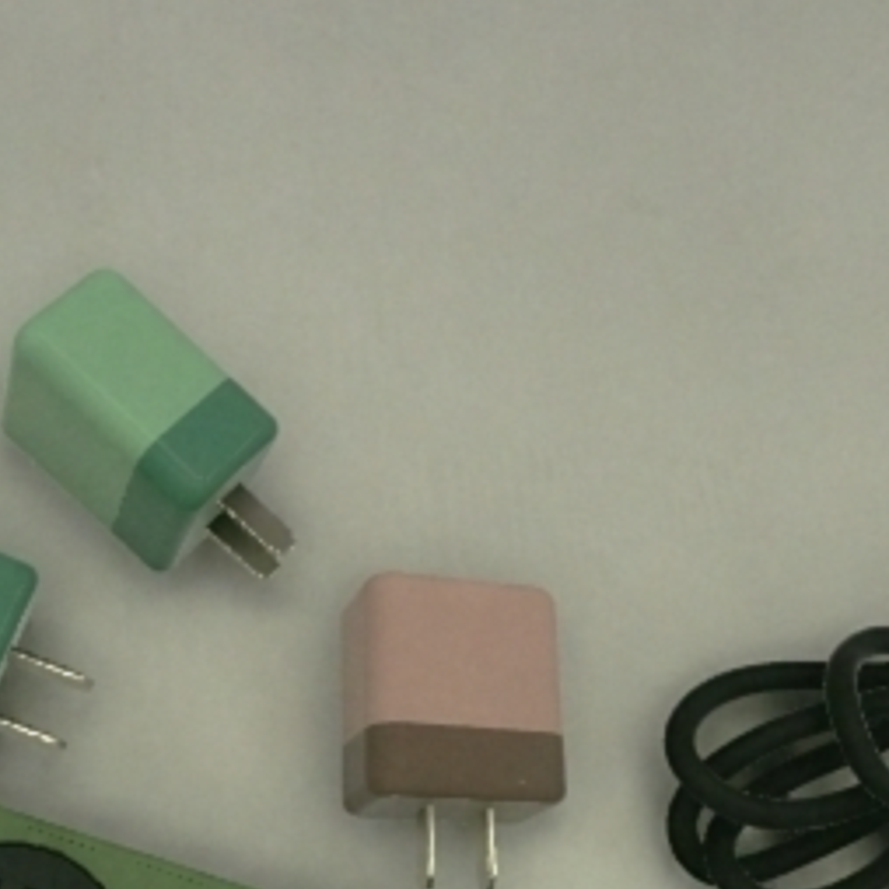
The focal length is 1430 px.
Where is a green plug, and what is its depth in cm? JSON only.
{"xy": [152, 481], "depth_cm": 25.8}
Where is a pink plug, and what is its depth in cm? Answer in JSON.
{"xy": [428, 705], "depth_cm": 27.3}
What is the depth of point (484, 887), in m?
0.279
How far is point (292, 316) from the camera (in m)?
0.323
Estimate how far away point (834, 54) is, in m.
0.422
